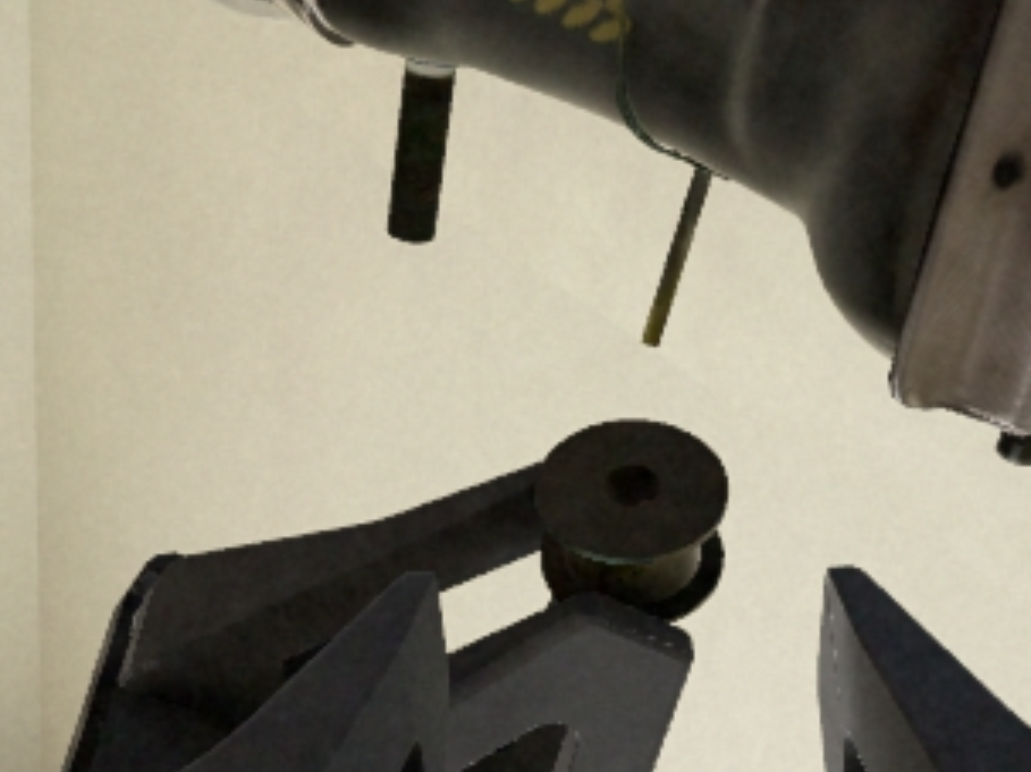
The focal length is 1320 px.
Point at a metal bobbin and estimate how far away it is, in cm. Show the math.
Location: (641, 522)
Endpoints: (541, 520), (720, 520)
Span in the image = 720 − 541 = 179 px
Real span ≈ 1.8 cm
Distance from the camera = focal length × real span / span in the image = 1320 × 1.8 / 179 = 13.3 cm
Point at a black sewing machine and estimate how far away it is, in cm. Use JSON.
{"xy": [1019, 32], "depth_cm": 20.8}
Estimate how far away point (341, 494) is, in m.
1.152
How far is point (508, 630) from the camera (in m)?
0.138
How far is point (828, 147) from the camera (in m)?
0.235
